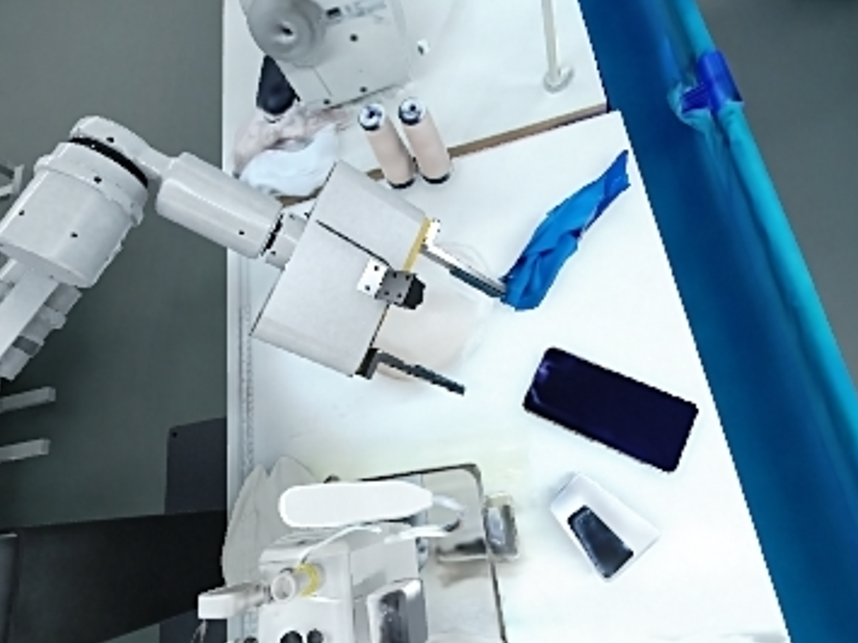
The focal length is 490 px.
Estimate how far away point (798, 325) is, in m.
0.491
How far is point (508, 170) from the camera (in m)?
0.613
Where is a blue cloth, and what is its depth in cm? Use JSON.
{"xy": [595, 197], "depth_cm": 55.0}
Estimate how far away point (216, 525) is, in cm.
79.2
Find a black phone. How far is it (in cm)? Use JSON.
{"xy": [605, 402], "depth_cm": 49.7}
